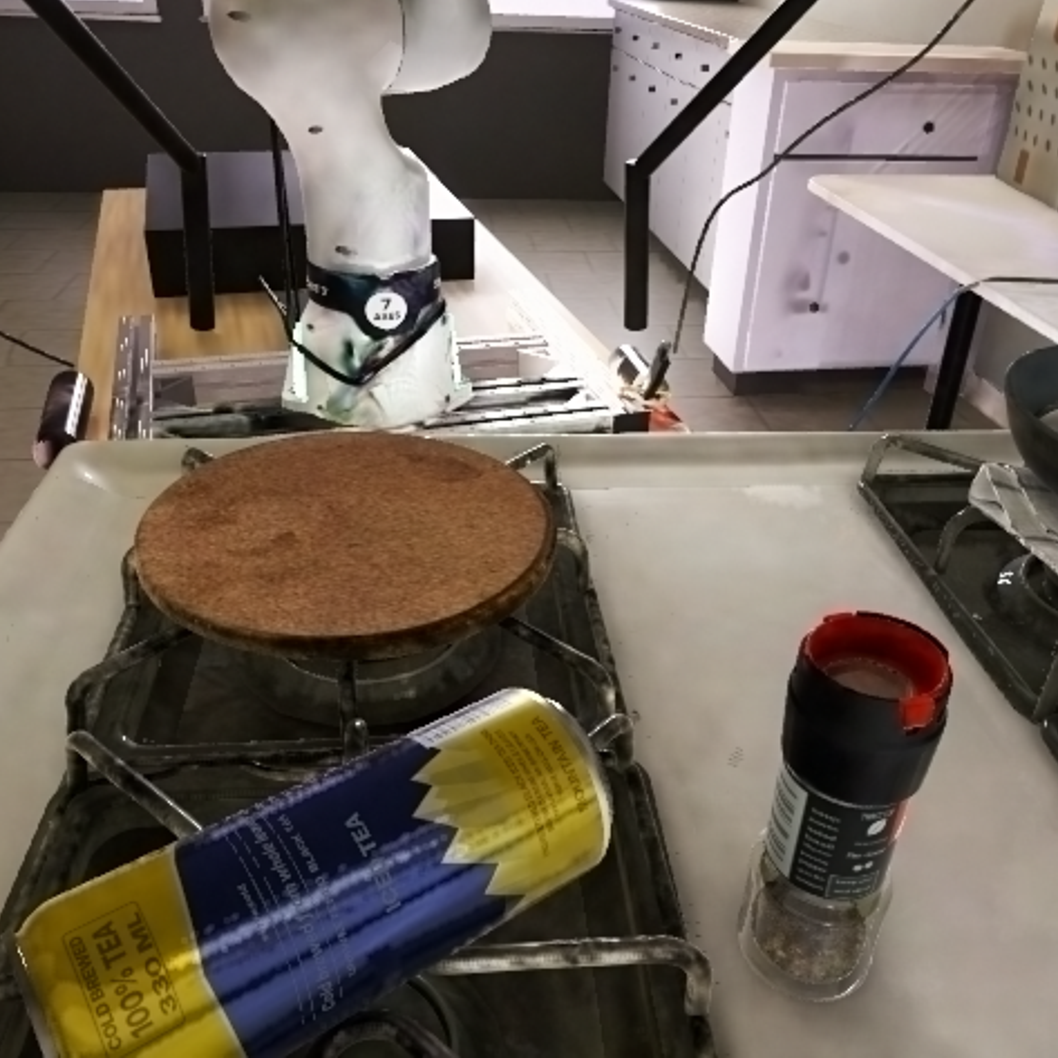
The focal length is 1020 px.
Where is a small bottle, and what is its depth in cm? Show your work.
Position in the image: (822, 938)
Edge pixels: (776, 786), (902, 825)
Apparent size = √((902 - 776)² + (825 - 786)²) = 132 px
Physical size ≈ 3.5 cm
Distance = focal length · physical size / apparent size = 1020 · 3.5 / 132 = 27.0 cm
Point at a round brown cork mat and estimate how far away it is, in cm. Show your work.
Position in the image: (262, 524)
Edge pixels: (134, 546), (556, 546)
Apparent size = 556 - 134 = 422 px
Physical size ≈ 18.0 cm
Distance = focal length · physical size / apparent size = 1020 · 18.0 / 422 = 43.5 cm
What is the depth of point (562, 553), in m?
0.530
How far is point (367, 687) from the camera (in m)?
0.455
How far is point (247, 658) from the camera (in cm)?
48.1
